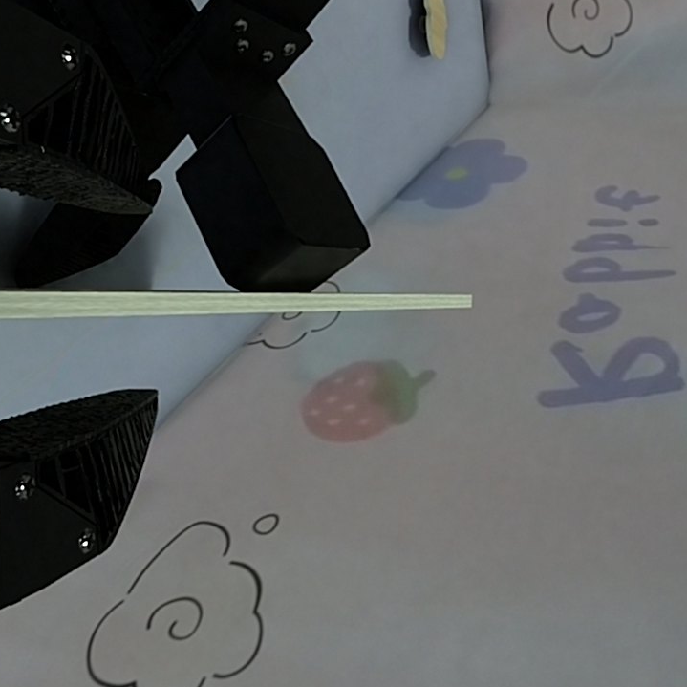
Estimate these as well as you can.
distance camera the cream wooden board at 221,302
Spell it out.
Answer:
Two hundred seven millimetres.
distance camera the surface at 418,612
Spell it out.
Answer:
Three hundred twenty-four millimetres.
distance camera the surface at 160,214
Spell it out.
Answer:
Four hundred fifty-eight millimetres.
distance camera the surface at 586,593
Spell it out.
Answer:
Three hundred four millimetres.
